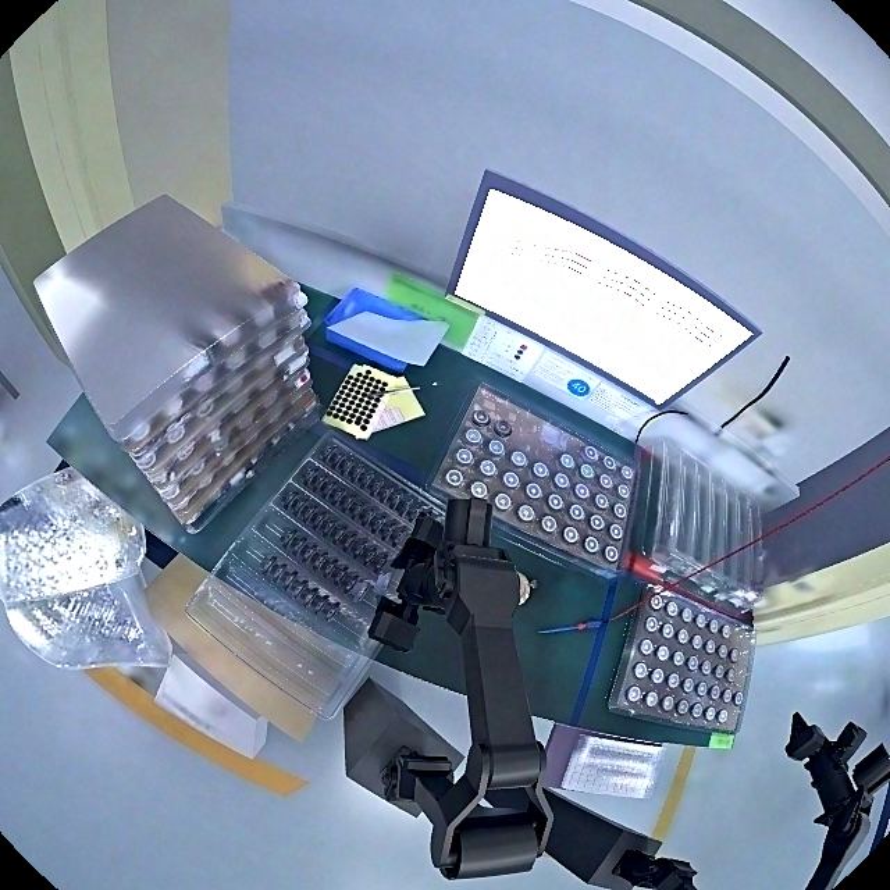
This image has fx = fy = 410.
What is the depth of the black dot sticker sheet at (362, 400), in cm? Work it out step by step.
Physical size ≈ 9.9 cm
Opposite edges: (339, 389), (382, 411)
Size in the image = √((382 − 339)² + (411 − 389)²) = 48 px
Depth = focal length × physical size ÷ size in the image = 410 × 9.9 ÷ 48 = 84.6 cm
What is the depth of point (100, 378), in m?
0.354
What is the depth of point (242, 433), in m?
0.581
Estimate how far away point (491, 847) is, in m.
0.187
